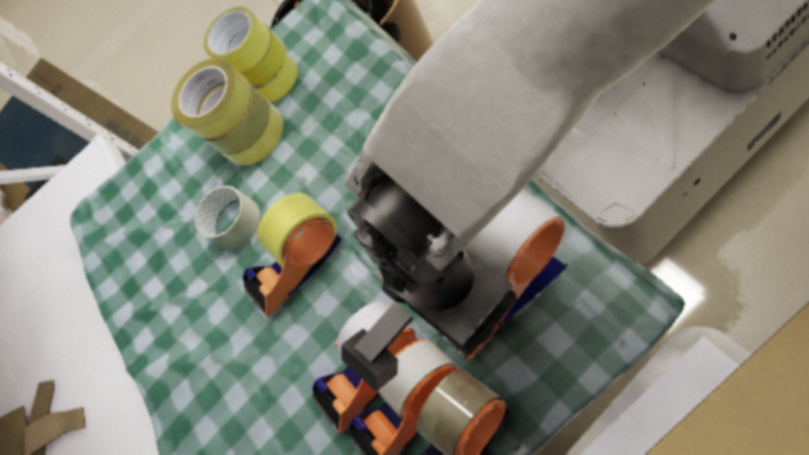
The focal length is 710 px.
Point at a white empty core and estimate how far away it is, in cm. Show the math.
Position in the image: (253, 217)
Edges: (200, 199), (253, 235)
Span in the image = sqrt((253 - 200)^2 + (235 - 199)^2) = 64 px
Actual span ≈ 9.6 cm
Distance = focal length * actual span / span in the image = 710 * 9.6 / 64 = 106.5 cm
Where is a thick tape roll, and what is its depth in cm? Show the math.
Position in the image: (187, 112)
Edges: (186, 129), (235, 68)
Span in the image = sqrt((235 - 186)^2 + (129 - 68)^2) = 78 px
Actual span ≈ 11.1 cm
Distance = focal length * actual span / span in the image = 710 * 11.1 / 78 = 101.0 cm
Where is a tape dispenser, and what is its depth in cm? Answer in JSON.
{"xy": [523, 275], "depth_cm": 67.7}
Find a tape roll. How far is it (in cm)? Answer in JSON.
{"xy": [212, 48], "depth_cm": 108.0}
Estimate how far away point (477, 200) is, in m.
0.413
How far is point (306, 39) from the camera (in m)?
1.175
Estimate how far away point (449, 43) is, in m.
0.377
